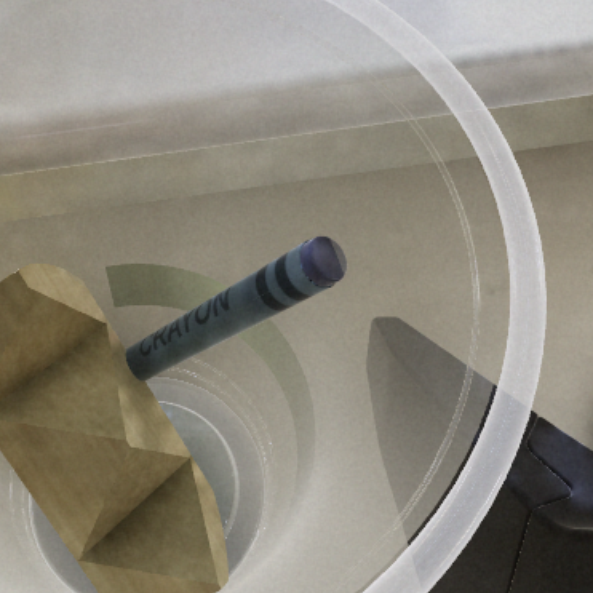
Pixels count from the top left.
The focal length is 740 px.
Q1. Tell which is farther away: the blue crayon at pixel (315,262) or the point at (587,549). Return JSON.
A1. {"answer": "blue crayon at pixel (315,262)"}

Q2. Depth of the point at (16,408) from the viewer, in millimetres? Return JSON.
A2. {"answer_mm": 133}

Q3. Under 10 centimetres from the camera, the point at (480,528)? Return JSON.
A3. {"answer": true}

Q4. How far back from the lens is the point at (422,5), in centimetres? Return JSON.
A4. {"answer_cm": 14.6}

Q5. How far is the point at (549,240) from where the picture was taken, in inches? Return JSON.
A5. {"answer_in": 8.3}

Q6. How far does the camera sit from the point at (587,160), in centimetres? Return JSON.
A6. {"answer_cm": 22.6}

